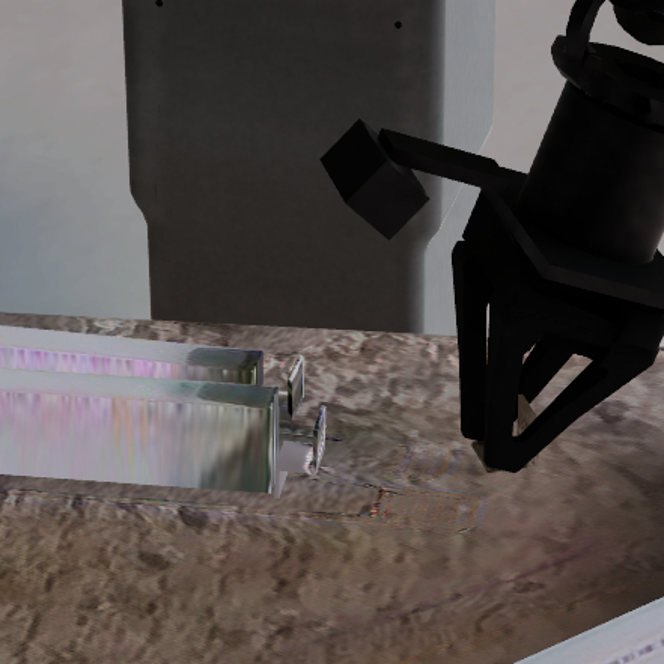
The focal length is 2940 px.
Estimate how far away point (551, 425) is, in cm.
115.4
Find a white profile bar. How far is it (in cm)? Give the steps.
Pixel: (124, 420)
Opposite edges: (102, 481), (109, 374)
Apparent span = sqrt((109 - 102)**2 + (481 - 374)**2) = 107 px
Physical span ~ 4.9 cm
Distance from the camera = focal length * physical span / apparent span = 2940 * 4.9 / 107 = 134.6 cm
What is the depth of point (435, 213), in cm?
165.1
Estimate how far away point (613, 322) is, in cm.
112.2
